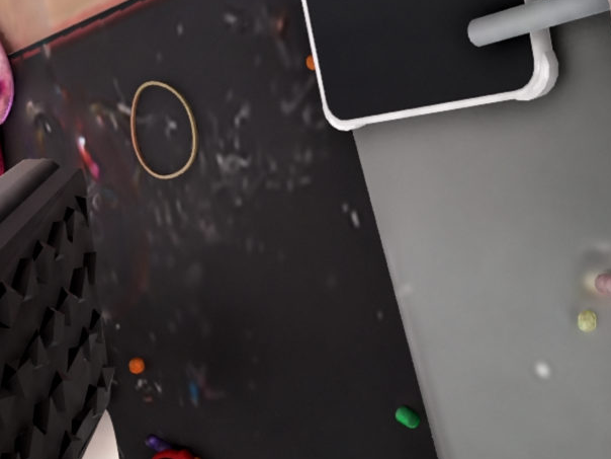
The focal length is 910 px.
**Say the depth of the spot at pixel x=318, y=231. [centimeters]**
Around 32.7 centimeters.

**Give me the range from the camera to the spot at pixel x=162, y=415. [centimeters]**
Around 41.5 centimeters.

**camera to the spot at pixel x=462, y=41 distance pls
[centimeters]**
Around 24.4 centimeters.

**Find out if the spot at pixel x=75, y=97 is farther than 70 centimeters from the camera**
No.

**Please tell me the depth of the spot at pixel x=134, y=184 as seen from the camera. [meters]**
Around 0.390 meters.

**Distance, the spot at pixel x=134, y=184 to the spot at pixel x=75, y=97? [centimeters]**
Around 4.9 centimeters.

